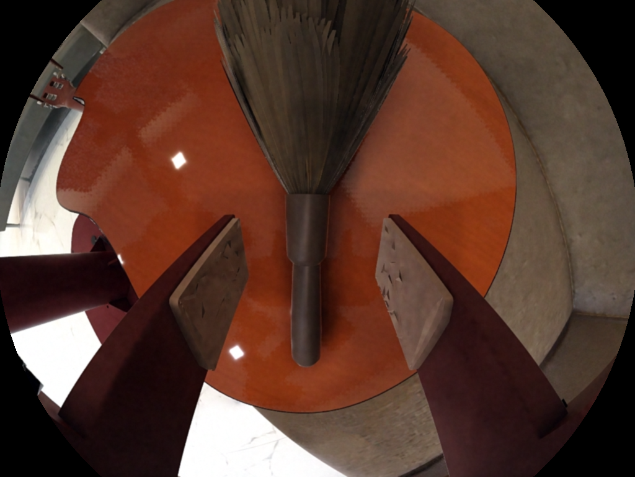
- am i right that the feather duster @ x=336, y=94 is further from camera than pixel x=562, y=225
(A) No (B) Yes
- A
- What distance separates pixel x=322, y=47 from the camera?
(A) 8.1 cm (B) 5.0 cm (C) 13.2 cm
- B
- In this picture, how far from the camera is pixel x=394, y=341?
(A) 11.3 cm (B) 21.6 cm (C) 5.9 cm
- A
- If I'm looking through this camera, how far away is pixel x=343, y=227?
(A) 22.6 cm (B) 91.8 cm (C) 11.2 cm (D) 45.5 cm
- C
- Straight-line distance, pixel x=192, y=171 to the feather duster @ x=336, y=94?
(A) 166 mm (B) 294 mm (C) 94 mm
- C
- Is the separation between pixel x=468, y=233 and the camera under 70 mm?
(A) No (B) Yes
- A
